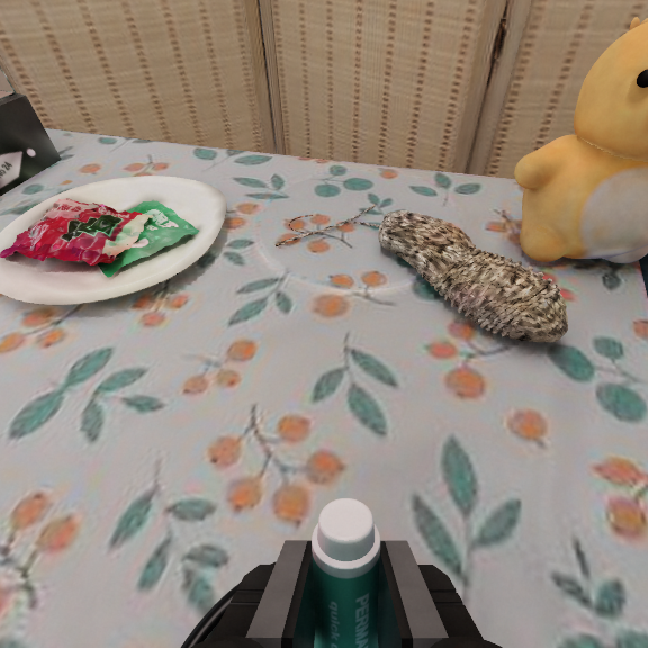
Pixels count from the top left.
The along-axis distance from the fingertips to the red snack packet at 66,230 works out to 26.1 cm.
My fingers reach the yellow plush toy at 624,178 once I move 22.2 cm right, 20.4 cm up and 20.4 cm forward.
The three-part move needed to put the fingertips on the green snack packet at 155,230 is 18.4 cm left, 19.0 cm up and 27.8 cm forward.
In the tool frame, the up-or-down offset from the tool line to the red snack packet at 66,230 is 18.4 cm up.
Measured from the fingertips, the white plate at 149,272 is 34.2 cm away.
